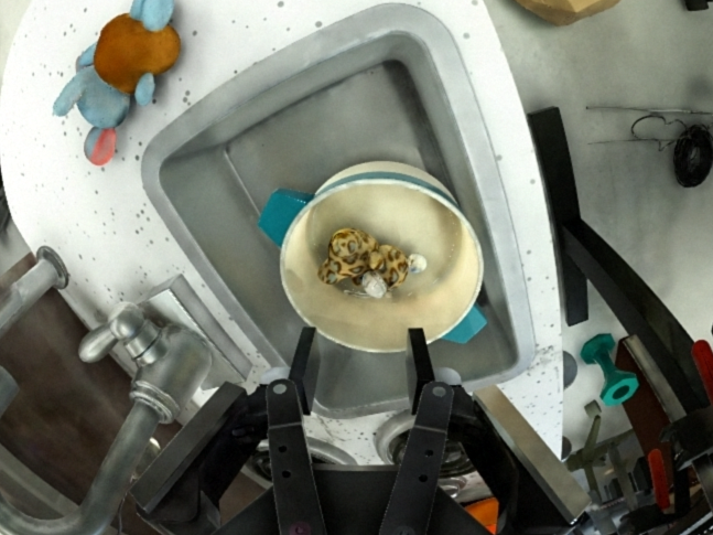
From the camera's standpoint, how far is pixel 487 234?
0.177 metres

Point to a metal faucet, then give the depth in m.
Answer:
[1,395], 0.098 m

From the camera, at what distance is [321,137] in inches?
8.70

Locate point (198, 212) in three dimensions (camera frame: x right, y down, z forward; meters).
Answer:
(-0.100, -0.036, 0.200)

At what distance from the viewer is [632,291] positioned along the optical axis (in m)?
0.424

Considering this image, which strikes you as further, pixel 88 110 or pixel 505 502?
pixel 88 110

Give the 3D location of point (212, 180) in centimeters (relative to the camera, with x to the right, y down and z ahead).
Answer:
(-9.9, -6.0, 21.7)

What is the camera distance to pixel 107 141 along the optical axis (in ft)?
0.481

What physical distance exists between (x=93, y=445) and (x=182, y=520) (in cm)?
25.5

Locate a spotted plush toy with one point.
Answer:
[359, 258]

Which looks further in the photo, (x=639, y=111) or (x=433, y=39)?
(x=639, y=111)

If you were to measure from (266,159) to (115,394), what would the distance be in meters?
0.265

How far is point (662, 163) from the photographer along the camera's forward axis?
1.968 ft

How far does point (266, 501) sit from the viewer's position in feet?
0.259

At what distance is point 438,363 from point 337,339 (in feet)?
0.279

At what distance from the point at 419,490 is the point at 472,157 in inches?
5.56

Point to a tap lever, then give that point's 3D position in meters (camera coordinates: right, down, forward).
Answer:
[123, 316], at (-0.141, 0.027, 0.173)

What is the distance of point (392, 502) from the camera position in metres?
0.071

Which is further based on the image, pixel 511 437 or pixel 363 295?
pixel 363 295

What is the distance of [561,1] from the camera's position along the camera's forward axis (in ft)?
1.190
